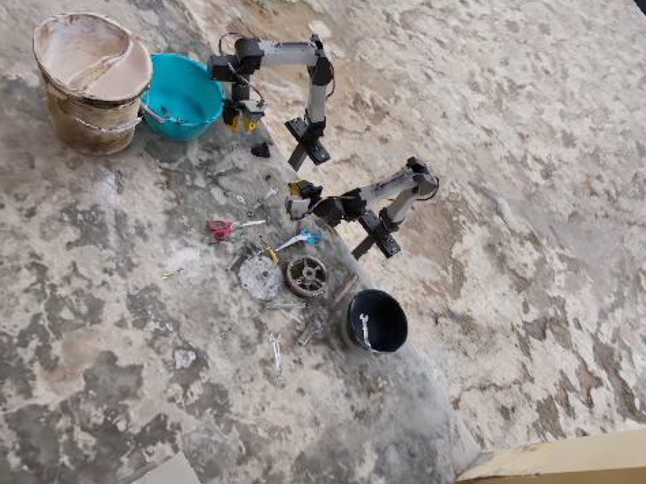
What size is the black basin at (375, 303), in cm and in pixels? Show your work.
Actual span ~ 21.2 cm
Edge pixels: (372, 351), (384, 291)
Span in the image = sqrt((384 - 372)**2 + (351 - 291)**2) = 61 px
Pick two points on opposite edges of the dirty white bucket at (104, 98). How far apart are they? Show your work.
Actual span ~ 29.9 cm
Edge pixels: (46, 93), (152, 67)
Span in the image = sqrt((152 - 46)**2 + (93 - 67)**2) = 109 px
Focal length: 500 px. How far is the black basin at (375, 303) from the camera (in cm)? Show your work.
Distance from the camera = focal length * actual span / span in the image = 500 * 21.2 / 61 = 173.8 cm
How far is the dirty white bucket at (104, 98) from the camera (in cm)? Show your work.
Distance from the camera = focal length * actual span / span in the image = 500 * 29.9 / 109 = 137.2 cm
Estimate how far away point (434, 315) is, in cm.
257.2
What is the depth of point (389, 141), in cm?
307.7
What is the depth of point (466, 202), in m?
3.265
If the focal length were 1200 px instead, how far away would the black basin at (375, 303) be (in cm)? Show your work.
Distance from the camera = focal length * actual span / span in the image = 1200 * 21.2 / 61 = 417.0 cm
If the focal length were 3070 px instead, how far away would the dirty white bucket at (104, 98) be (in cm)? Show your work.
Distance from the camera = focal length * actual span / span in the image = 3070 * 29.9 / 109 = 842.1 cm
